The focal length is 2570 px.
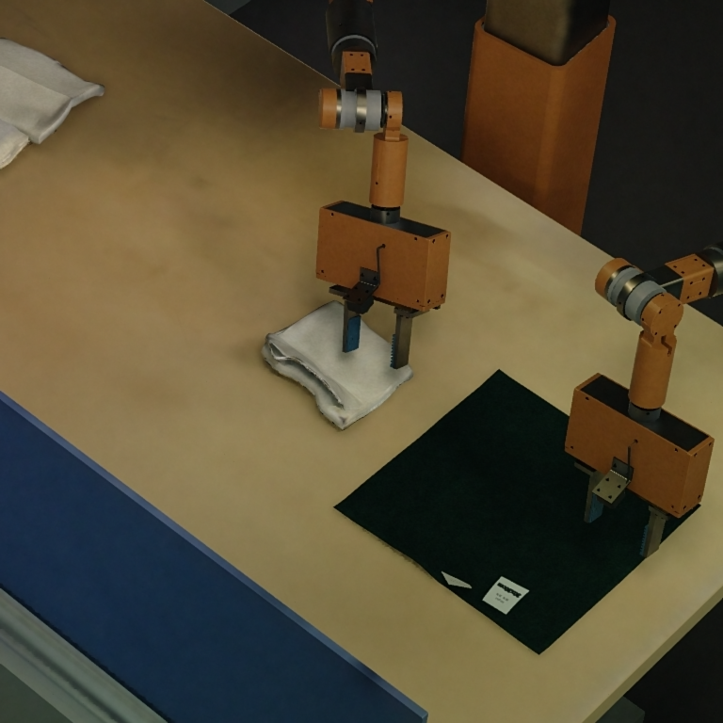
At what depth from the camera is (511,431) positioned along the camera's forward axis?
3.05 metres

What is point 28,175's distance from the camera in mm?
3309

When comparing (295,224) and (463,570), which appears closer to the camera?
(463,570)

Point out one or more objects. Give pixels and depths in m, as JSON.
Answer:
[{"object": "folded white towel", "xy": [37, 113], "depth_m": 3.338}]

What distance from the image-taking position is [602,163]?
450.9 cm

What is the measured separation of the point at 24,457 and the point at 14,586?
0.22m

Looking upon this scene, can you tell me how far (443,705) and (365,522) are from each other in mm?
262

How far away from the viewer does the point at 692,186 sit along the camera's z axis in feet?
14.70

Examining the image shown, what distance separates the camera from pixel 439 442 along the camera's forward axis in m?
3.03

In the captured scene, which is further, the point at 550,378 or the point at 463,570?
the point at 550,378

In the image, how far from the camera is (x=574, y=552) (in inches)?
115.14

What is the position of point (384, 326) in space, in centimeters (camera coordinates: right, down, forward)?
(2.8, -4.3, 316.0)

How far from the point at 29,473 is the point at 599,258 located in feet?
3.24

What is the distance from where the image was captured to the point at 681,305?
8.789ft

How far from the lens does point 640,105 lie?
4.62 m

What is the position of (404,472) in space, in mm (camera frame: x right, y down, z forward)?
(50, 129, 2993)

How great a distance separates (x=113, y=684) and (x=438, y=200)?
0.91m

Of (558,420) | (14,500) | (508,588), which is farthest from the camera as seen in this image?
(558,420)
